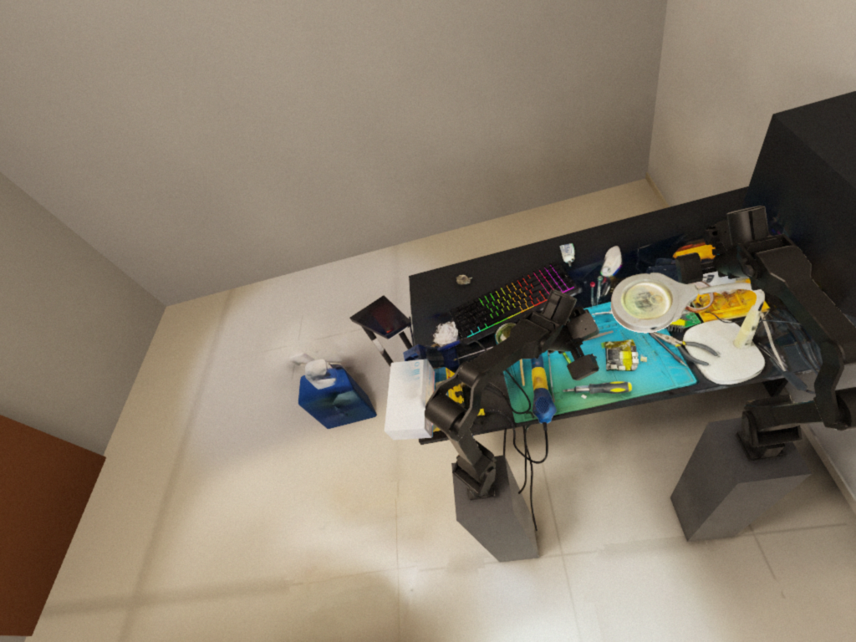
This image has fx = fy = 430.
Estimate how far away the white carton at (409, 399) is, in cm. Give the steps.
Physical span ≈ 20.1 cm
Edge pixels: (408, 438), (411, 360)
Apparent span = sqrt((411 - 408)^2 + (438 - 360)^2) = 78 px
Distance from the camera = focal length * physical span / apparent span = 430 * 20.1 / 78 = 110.8 cm
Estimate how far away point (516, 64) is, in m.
1.94
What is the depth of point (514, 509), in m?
1.04
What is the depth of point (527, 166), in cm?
234.5
